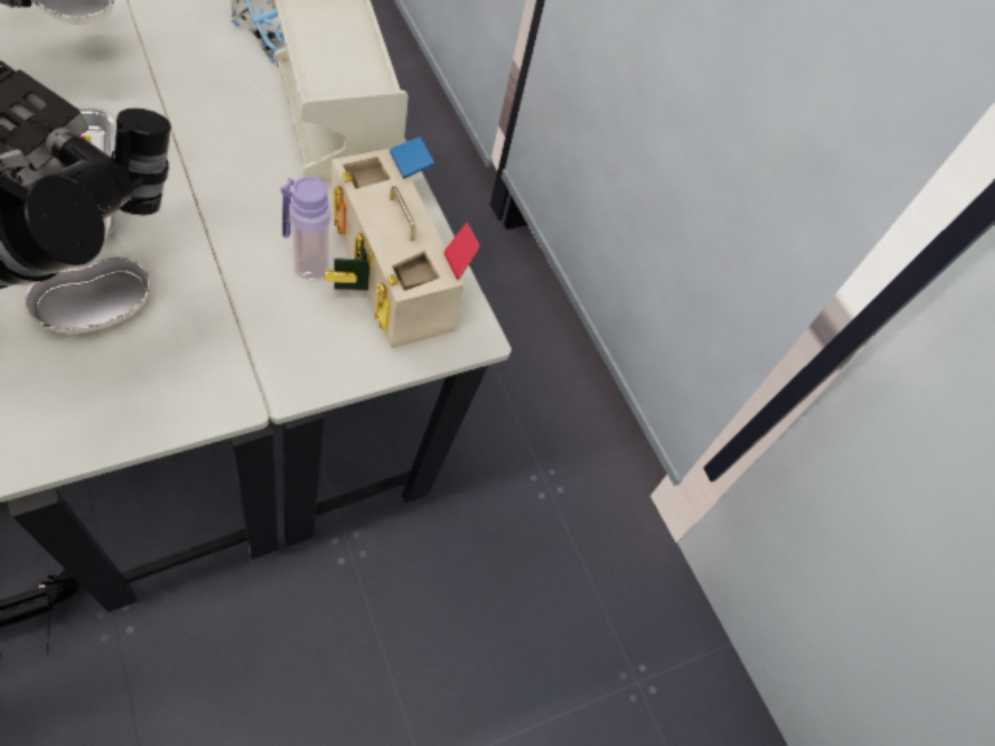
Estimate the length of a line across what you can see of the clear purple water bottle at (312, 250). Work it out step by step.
Actual size: about 6.0 cm
Edge pixels: (292, 250), (331, 250)
Apparent size = 331 - 292 = 39 px
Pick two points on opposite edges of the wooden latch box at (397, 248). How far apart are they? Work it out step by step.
Actual size: about 32.0 cm
Edge pixels: (372, 152), (421, 340)
Apparent size = sqrt((421 - 372)^2 + (340 - 152)^2) = 194 px
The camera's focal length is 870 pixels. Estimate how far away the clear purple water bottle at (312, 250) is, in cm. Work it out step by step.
Distance from the camera = focal length * actual size / apparent size = 870 * 6.0 / 39 = 133.8 cm
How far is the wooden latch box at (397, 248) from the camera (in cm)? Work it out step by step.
Distance from the camera = focal length * actual size / apparent size = 870 * 32.0 / 194 = 143.5 cm
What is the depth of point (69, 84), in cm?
155.9
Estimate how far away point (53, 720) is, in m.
1.68
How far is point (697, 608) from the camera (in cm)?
200.7
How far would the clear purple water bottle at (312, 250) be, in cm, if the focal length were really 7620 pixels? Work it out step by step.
Distance from the camera = focal length * actual size / apparent size = 7620 * 6.0 / 39 = 1172.3 cm
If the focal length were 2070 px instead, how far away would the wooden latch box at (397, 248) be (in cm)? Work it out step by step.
Distance from the camera = focal length * actual size / apparent size = 2070 * 32.0 / 194 = 341.4 cm
